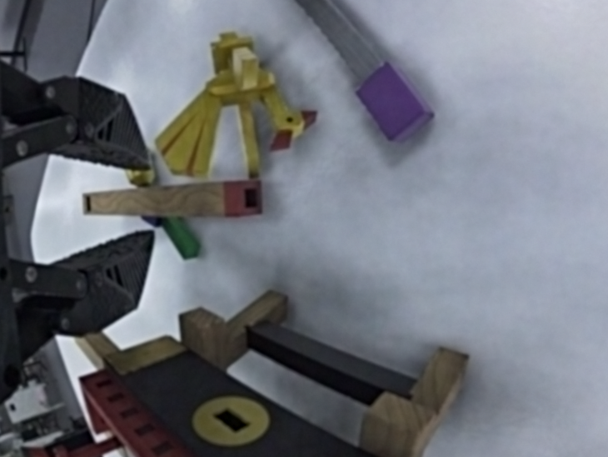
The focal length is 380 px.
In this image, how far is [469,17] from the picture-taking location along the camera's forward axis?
3.97 inches

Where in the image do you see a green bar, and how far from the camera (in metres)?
(173, 228), 0.210 metres

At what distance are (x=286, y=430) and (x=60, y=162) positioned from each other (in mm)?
432

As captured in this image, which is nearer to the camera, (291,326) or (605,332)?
(605,332)

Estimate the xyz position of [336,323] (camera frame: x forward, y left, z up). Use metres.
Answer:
(0.155, -0.014, -0.040)

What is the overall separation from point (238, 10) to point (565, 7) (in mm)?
144

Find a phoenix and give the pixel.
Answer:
(186, 144)

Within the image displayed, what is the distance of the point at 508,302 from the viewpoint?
10.9 centimetres

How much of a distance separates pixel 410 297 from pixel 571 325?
0.192 ft

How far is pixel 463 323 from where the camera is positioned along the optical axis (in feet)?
0.392

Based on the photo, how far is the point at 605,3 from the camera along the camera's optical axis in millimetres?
72

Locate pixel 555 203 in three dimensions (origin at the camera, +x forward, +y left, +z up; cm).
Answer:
(9.5, -7.5, 0.7)

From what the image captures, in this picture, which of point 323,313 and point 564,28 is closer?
point 564,28

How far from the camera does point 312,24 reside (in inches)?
5.47

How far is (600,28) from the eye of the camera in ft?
0.247

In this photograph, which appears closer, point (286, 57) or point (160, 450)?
point (160, 450)

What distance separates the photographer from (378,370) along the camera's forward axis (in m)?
0.123

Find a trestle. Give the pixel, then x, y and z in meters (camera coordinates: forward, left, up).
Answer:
(414,424), at (0.083, -0.028, -0.048)

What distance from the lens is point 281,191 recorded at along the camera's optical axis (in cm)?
16.4

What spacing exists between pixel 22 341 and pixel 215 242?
0.124m
